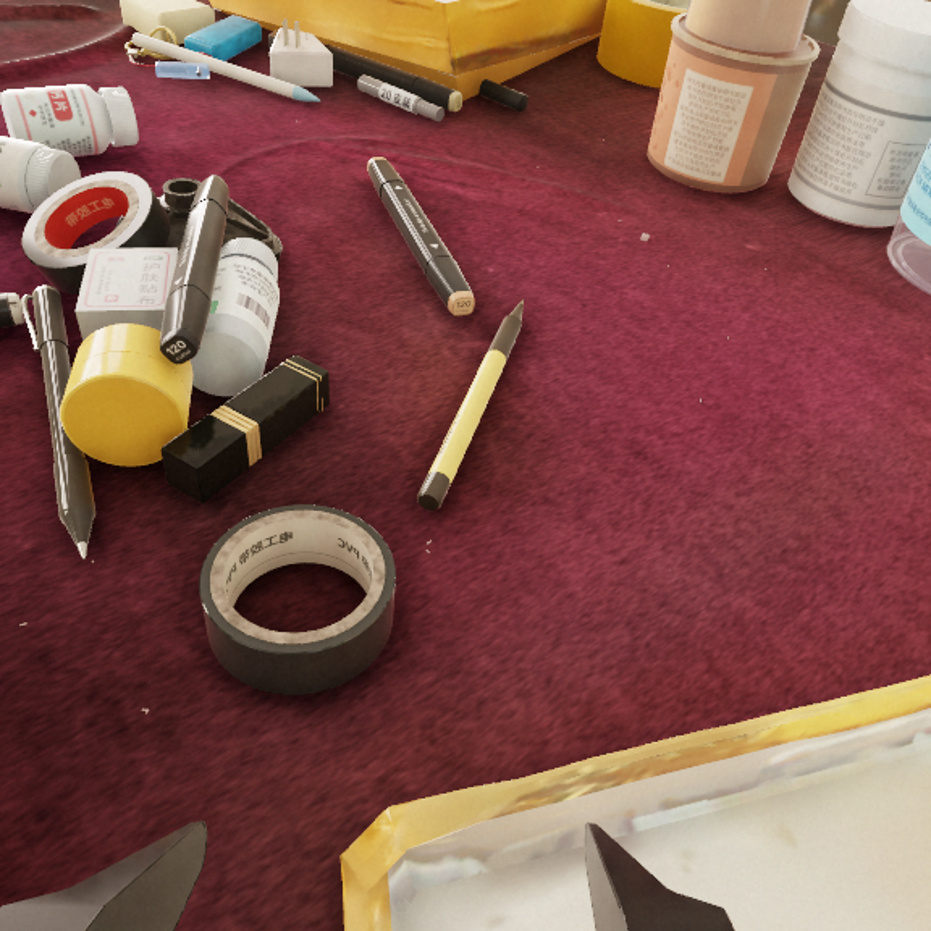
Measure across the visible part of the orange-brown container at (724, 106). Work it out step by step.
Actual size ≈ 8.0 cm
Edge pixels: (659, 94), (790, 119)
Apparent size = √((790 - 659)² + (119 - 94)²) = 133 px
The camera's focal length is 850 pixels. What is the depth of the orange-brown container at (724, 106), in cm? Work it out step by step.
Depth = focal length · actual size / apparent size = 850 · 8.0 / 133 = 51.1 cm
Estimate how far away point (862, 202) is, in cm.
50.8
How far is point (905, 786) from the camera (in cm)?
24.4
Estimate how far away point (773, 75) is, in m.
0.484
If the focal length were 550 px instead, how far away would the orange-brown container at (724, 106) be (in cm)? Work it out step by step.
Depth = focal length · actual size / apparent size = 550 · 8.0 / 133 = 33.1 cm
